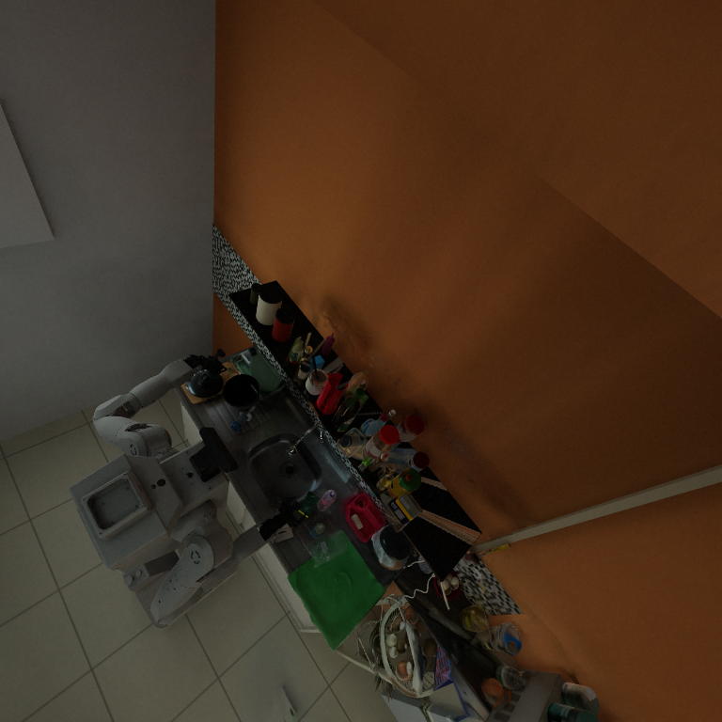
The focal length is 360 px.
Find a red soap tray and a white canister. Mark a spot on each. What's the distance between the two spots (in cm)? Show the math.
Red soap tray: pixel (361, 507), depth ~ 203.0 cm
White canister: pixel (271, 291), depth ~ 161.1 cm
Offset across the image ~ 119.4 cm
Depth offset = 203.0 - 161.1 = 41.9 cm
Total distance = sqrt(offset across the image**2 + depth offset**2) = sqrt(119.4**2 + 41.9**2) = 126.5 cm
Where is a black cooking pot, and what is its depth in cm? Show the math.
Pixel: (235, 394)
Edges: (223, 391), (260, 391)
Apparent size = 260 - 223 = 37 px
Physical size ~ 20.8 cm
Depth = focal length * physical size / apparent size = 360 * 20.8 / 37 = 202.4 cm
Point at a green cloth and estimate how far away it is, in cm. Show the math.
Pixel: (337, 587)
Edges: (308, 612), (368, 568)
Apparent size = sqrt((368 - 308)**2 + (612 - 568)**2) = 74 px
Physical size ~ 34.8 cm
Depth = focal length * physical size / apparent size = 360 * 34.8 / 74 = 169.3 cm
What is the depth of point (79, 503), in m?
1.009
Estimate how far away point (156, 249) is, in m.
2.068
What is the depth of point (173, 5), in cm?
134.1
